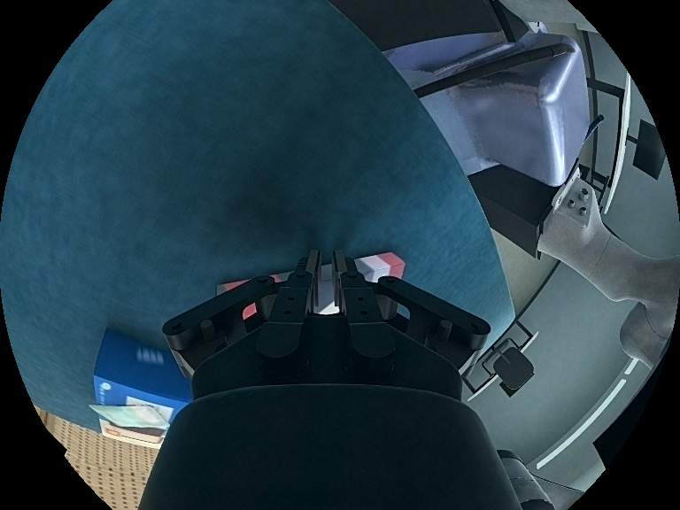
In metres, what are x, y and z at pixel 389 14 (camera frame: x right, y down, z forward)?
(0.063, -0.307, 0.183)

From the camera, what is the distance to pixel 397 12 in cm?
17.3

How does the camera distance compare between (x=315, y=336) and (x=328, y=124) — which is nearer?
(x=315, y=336)

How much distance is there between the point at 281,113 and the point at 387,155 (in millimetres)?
76

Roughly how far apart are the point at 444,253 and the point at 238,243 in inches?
7.92

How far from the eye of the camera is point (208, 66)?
0.079m

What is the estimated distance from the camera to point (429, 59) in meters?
0.281

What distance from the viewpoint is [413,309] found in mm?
95

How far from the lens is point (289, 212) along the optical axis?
0.145m

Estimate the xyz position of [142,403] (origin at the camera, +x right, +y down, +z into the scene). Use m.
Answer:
(-0.167, 0.125, 0.120)

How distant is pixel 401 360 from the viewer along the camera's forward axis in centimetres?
6.4

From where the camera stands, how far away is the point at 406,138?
147mm

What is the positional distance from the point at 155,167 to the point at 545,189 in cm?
59.5

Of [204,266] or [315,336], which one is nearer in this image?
[315,336]

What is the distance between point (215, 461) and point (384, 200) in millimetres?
172

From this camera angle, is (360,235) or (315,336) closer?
(315,336)

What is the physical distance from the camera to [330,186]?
0.480ft

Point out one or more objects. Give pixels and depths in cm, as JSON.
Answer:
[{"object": "pale green small packet", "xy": [142, 417], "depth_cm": 12.1}]
